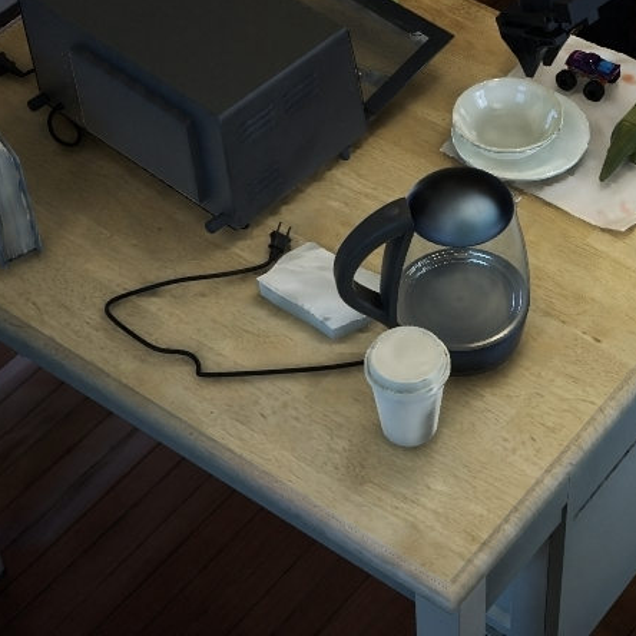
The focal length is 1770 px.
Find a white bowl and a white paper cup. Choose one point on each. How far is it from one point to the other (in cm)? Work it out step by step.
White bowl: pixel (494, 122), depth ≈ 223.0 cm
White paper cup: pixel (403, 430), depth ≈ 188.1 cm
Gap in the image plane ≈ 37.6 cm
Depth gap = 223.0 - 188.1 = 34.9 cm
Straight-line distance = sqrt(gap in the image plane^2 + depth gap^2) = sqrt(37.6^2 + 34.9^2) = 51.3 cm
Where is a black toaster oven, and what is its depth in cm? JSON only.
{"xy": [310, 69], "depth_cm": 205.1}
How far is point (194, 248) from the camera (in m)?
2.111
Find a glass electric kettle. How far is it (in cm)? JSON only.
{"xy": [463, 291], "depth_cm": 186.7}
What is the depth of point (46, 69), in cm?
219.9
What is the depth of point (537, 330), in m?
2.019
